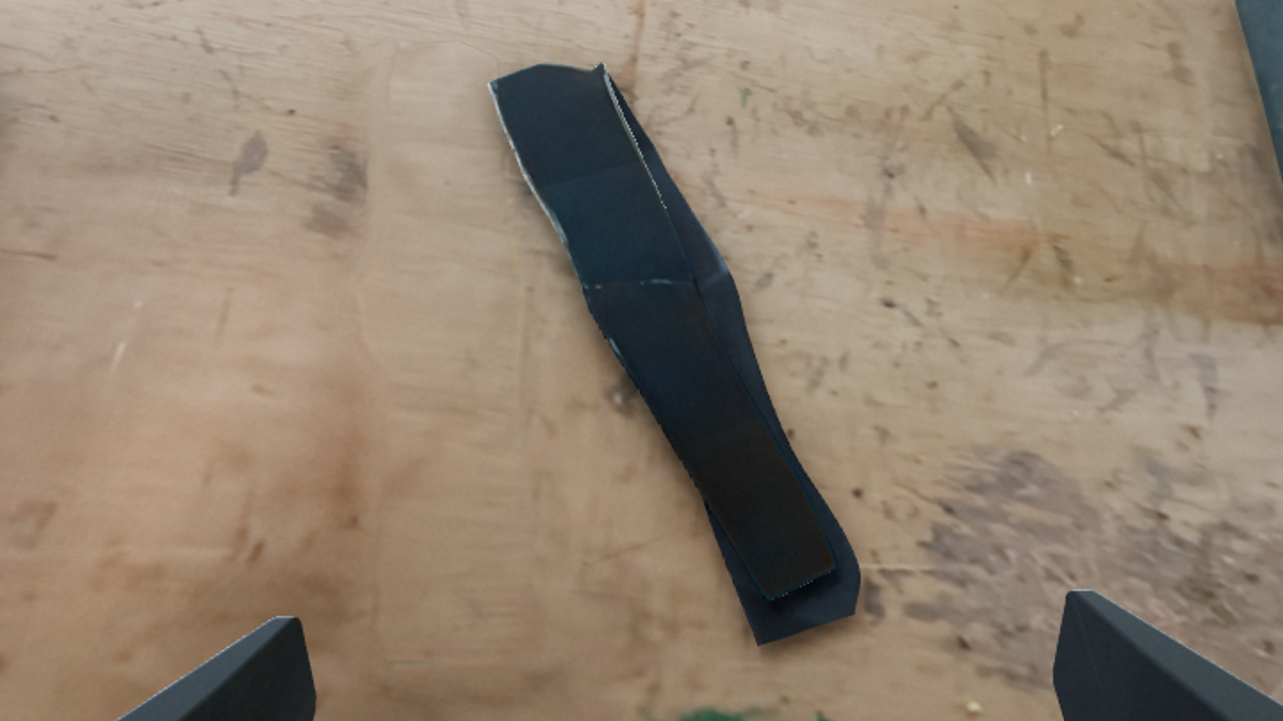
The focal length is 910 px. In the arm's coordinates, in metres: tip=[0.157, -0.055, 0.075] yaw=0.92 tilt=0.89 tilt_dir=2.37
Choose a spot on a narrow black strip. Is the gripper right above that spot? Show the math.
Narrow black strip: at (710, 440)
Going straight down, the gripper lands at: (601, 709)
Error right in the picture: about 0.030 m
Error up in the picture: about 0.072 m
Picture right, in the arm's axes = (cos(yaw), sin(yaw)) = (cos(0.92), sin(0.92)) = (0.606, 0.796)
Picture up, in the arm's axes = (-sin(yaw), cos(yaw)) = (-0.796, 0.606)
Move = error right * picture right + error up * picture up = 0.030 * (0.606, 0.796) + 0.072 * (-0.796, 0.606) = (-0.039, 0.068) m
New position = tip + move = (0.157, -0.055) + (-0.039, 0.068) = (0.118, 0.013) m
Length of the move = sqrt((-0.039)^2 + 0.068^2) = 0.078 m
Lined up (within 0.02 m)? 0.078 >= 0.02, so no
